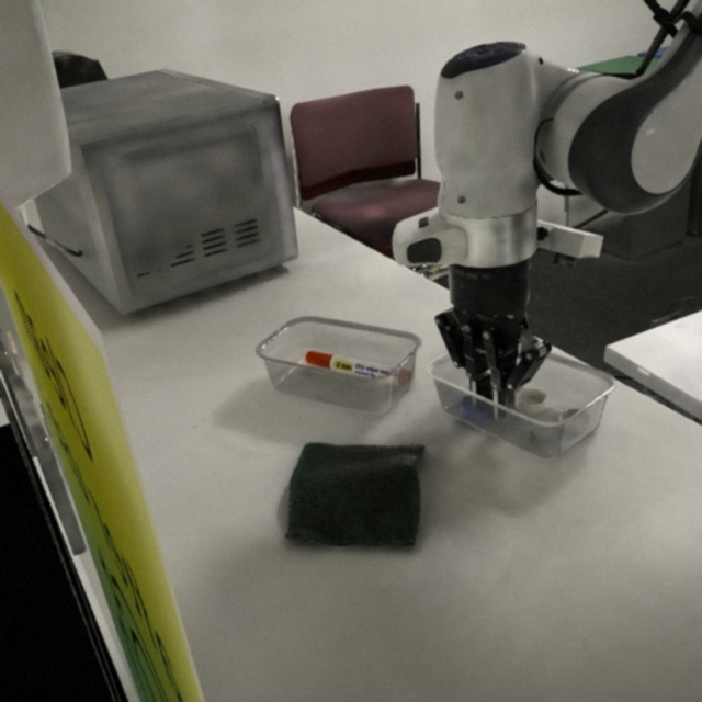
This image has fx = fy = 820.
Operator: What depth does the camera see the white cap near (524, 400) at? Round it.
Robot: 0.86 m
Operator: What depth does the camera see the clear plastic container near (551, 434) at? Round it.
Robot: 0.75 m
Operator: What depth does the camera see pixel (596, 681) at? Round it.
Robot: 0.56 m
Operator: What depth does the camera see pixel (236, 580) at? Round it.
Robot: 0.68 m
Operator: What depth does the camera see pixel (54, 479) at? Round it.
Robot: 0.45 m
